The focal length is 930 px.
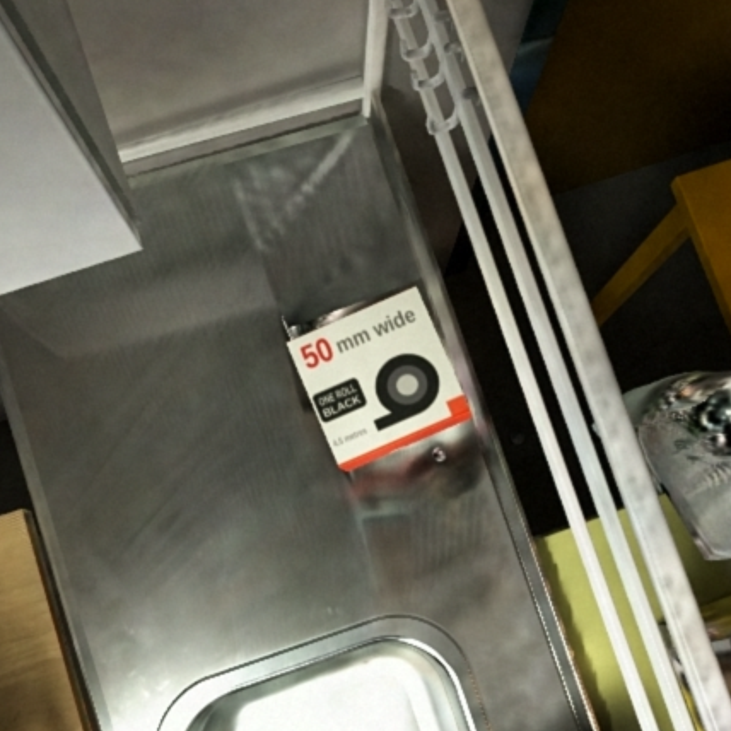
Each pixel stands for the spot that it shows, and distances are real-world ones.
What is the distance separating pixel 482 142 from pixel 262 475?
1.672 ft

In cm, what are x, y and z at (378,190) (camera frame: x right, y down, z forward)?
(1.8, -22.1, 122.7)

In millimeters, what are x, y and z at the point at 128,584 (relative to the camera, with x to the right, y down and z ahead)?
(-281, 262, 1101)

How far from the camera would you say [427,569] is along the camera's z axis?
111.3 cm

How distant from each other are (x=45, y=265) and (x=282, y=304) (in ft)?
1.729

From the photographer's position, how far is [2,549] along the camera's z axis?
110.2cm

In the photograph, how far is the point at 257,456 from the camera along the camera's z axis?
1.141m

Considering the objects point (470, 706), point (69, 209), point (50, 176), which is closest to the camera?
point (50, 176)

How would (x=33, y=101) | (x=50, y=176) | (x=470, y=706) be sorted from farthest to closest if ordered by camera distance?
1. (x=470, y=706)
2. (x=50, y=176)
3. (x=33, y=101)

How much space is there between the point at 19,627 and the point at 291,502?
345 millimetres

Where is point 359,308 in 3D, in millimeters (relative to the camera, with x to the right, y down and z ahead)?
(-6, -68, 1153)

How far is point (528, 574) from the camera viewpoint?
1110 mm

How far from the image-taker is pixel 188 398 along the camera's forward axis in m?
1.156

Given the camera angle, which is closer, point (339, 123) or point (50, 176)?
point (50, 176)

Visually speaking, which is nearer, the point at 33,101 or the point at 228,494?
the point at 33,101

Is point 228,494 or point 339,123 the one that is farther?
point 339,123

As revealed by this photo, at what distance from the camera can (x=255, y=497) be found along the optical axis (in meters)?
1.129

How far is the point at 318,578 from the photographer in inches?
43.62

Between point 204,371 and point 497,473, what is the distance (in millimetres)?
382

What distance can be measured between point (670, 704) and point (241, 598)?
21.66 inches

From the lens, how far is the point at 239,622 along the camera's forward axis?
3.587 ft

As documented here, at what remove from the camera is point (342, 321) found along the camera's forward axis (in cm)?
109.5

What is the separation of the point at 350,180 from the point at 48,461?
0.514 meters
